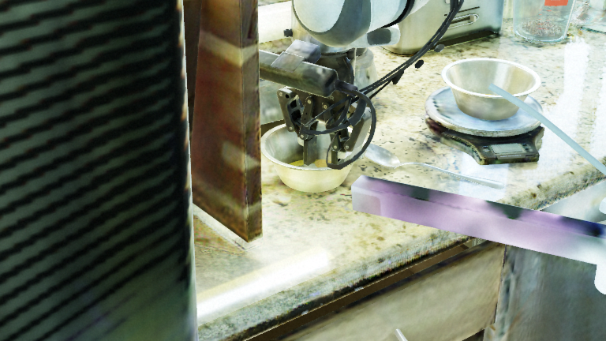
Query: The spot at (248, 167) is how far from the camera (m)? A rough figure will do. Return JSON.
Result: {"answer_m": 1.0}
Query: Please report the distance between the lens and the silver spoon @ (372, 149). [m] A rough figure will do. Return JSON.
Result: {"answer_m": 1.3}
Query: Distance of the spot at (526, 269) from the lens (m)? A rough figure will do. Return JSON.
Result: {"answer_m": 1.3}
Query: Estimate the real-world distance between the silver spoon @ (372, 149) and the spot at (569, 332). [m] A rough figure will do. Return JSON.
Result: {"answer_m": 0.5}
